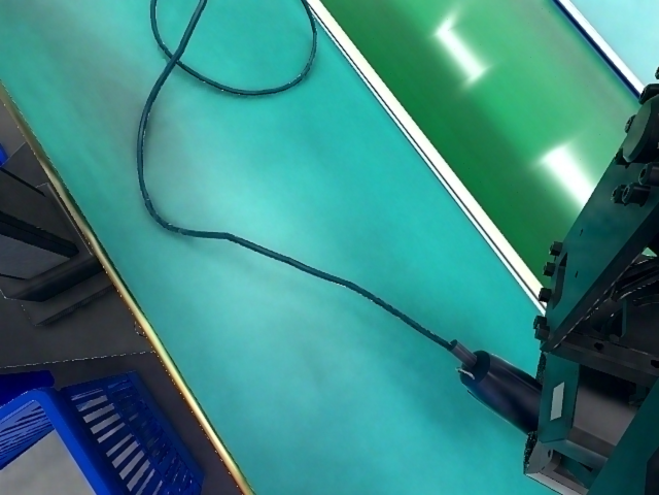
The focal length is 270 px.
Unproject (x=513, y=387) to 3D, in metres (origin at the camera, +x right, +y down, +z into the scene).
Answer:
(0.138, 0.105, 0.206)

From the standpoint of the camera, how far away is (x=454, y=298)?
12.76 inches

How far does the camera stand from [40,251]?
43.9cm

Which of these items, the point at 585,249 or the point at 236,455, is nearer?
the point at 585,249

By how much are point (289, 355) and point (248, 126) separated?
25.6cm

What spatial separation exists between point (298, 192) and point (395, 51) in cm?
29.2

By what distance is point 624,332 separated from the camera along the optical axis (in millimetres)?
91

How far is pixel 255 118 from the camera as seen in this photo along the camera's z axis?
1.062ft

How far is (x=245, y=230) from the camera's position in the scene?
28.6 centimetres

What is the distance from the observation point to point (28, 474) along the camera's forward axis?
0.61 meters

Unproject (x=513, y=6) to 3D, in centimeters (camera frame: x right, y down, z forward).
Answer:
(35.2, -46.0, 52.6)

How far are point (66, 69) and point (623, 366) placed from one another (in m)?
0.47

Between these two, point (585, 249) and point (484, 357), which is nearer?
point (585, 249)

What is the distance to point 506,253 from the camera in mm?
351

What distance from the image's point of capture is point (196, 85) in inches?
12.46

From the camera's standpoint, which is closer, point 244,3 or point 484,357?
point 484,357

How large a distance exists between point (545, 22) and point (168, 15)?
67.0 centimetres

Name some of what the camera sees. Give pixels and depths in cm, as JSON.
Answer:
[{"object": "dark screwdriver cord", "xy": [175, 61], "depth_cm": 27.0}, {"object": "dark electric screwdriver", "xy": [497, 376], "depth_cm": 20.8}, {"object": "blue crate", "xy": [67, 428], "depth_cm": 44.1}]
